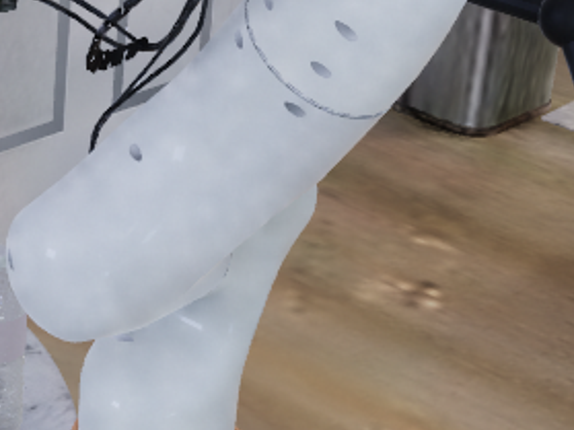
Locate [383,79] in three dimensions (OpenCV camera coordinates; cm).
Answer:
(5.5, -7.8, 107.3)

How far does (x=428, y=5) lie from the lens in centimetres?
104.1

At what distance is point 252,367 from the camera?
3395 millimetres

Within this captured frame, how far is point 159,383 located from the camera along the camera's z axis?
49.32 inches

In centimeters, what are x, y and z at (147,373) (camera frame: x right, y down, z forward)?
(-9.5, 10.7, 125.7)

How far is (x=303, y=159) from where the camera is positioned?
111.9 cm

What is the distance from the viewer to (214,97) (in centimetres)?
111.3

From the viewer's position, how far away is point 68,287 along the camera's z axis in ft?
3.735

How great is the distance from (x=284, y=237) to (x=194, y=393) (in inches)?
4.82

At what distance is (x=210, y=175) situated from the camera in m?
1.129

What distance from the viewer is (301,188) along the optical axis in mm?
1150

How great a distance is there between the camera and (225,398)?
1270 mm

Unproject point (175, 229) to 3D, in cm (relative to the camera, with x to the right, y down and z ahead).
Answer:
(-6.8, 0.9, 114.2)
